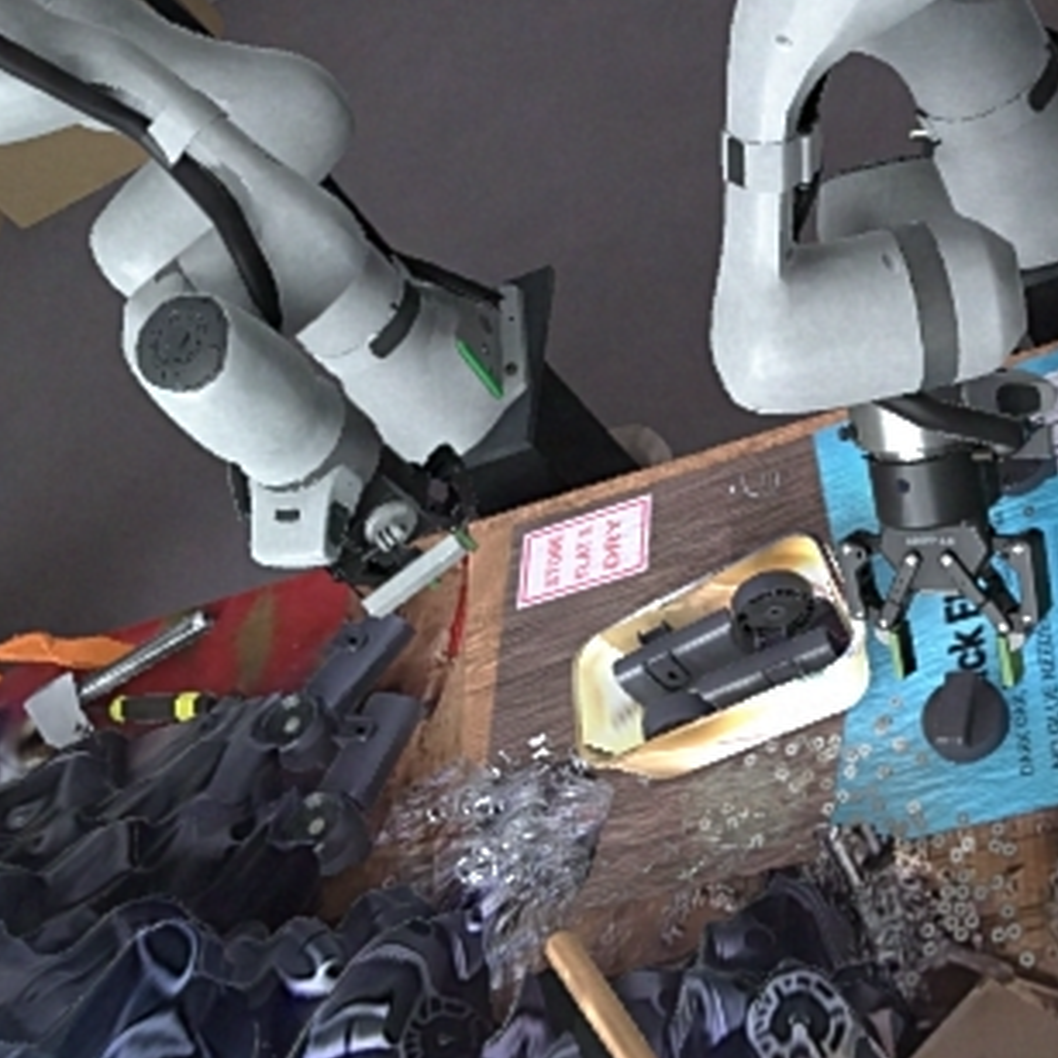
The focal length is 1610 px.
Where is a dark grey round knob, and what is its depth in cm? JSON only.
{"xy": [959, 721], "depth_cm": 109.6}
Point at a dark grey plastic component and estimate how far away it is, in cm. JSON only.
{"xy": [332, 697], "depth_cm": 140.8}
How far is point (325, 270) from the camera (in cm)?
112.5
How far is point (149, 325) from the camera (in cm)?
105.4
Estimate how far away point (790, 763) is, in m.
1.18
